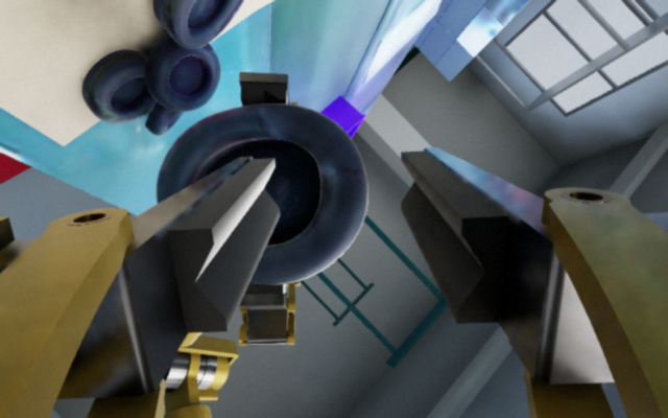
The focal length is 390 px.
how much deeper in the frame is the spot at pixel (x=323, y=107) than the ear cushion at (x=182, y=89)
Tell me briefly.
It's 85.0 cm farther away.
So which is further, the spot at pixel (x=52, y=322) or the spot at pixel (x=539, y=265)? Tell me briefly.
The spot at pixel (x=539, y=265) is farther.
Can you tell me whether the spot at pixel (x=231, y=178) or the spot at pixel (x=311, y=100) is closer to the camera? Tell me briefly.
The spot at pixel (x=231, y=178), I think.
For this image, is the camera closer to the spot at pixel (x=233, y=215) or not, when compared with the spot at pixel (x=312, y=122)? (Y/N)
Y
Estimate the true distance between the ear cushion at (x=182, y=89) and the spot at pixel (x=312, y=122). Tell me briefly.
That's roughly 32.8 cm.
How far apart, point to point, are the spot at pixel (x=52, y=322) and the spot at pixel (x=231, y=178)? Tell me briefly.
Around 7.5 cm, point to point.
